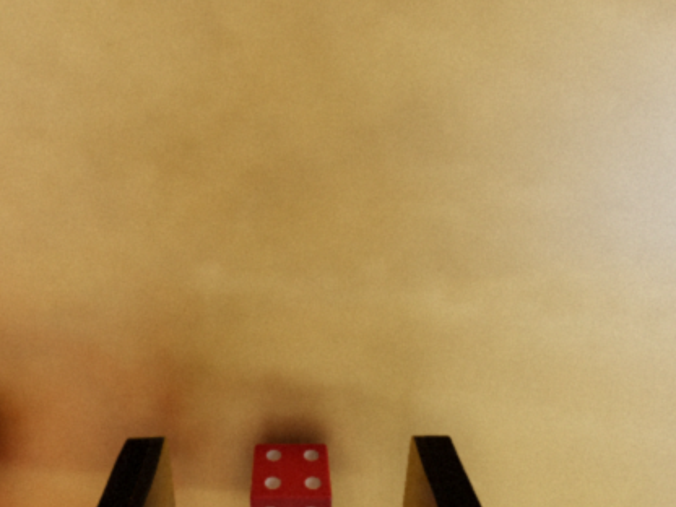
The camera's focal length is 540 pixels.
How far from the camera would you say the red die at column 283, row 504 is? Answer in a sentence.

I'd say 9.2 centimetres.

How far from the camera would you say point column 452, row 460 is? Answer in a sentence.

I'd say 8.8 centimetres.

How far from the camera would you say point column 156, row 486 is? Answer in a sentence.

I'd say 8.1 centimetres.

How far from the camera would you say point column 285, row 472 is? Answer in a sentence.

I'd say 9.7 centimetres.

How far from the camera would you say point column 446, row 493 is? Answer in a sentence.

I'd say 8.1 centimetres.

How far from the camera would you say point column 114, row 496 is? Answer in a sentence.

I'd say 7.6 centimetres.

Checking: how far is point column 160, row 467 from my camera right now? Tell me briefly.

Looks like 8.4 centimetres.

